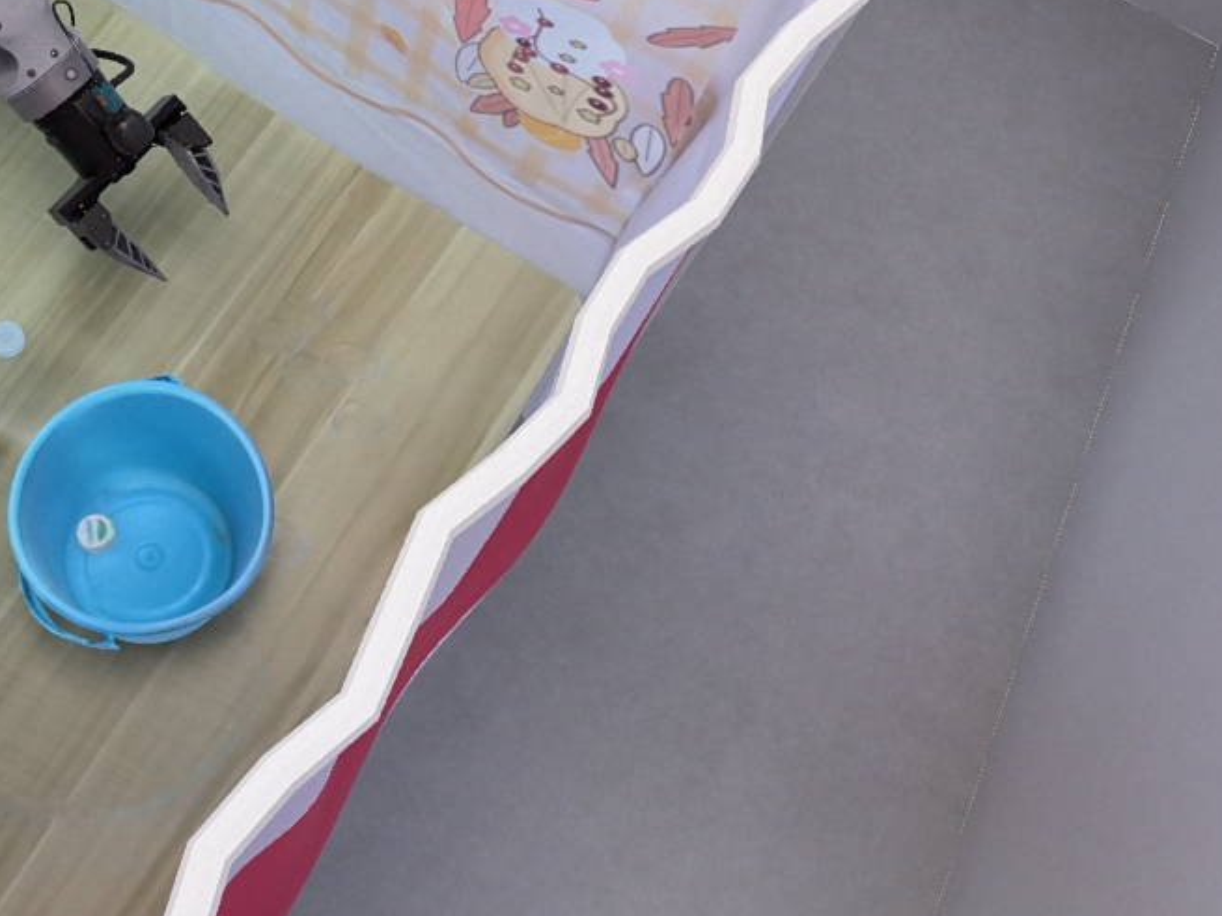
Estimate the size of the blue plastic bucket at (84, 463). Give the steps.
Real span ≈ 20.5 cm
Edge pixels: (9, 537), (272, 487)
Span in pixels = sqrt((272 - 9)^2 + (537 - 487)^2) = 268 px
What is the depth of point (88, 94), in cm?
116.8
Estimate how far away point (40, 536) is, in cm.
125.7
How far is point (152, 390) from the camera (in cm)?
123.9
